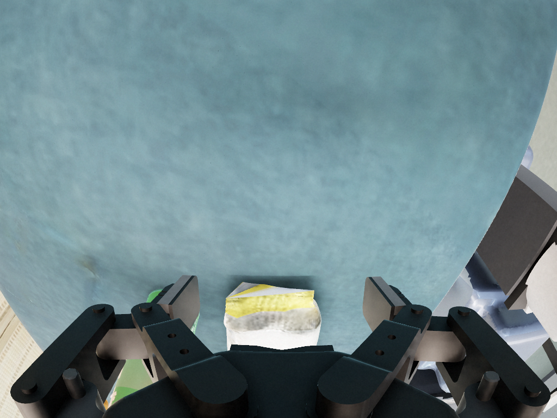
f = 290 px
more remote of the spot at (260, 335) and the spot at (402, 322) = spot at (260, 335)
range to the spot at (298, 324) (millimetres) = 269
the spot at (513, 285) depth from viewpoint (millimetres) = 300
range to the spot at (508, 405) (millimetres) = 43
